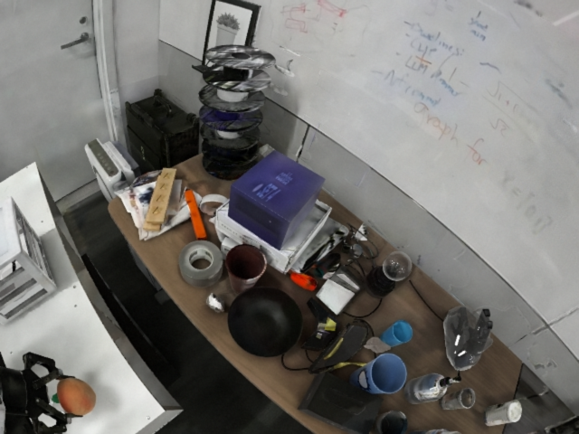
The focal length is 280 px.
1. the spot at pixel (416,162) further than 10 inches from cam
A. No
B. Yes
B.
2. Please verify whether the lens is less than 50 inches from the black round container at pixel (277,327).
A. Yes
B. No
A.
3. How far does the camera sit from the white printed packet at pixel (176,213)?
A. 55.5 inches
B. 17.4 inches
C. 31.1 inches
C.
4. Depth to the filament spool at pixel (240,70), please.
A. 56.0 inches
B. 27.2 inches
B.
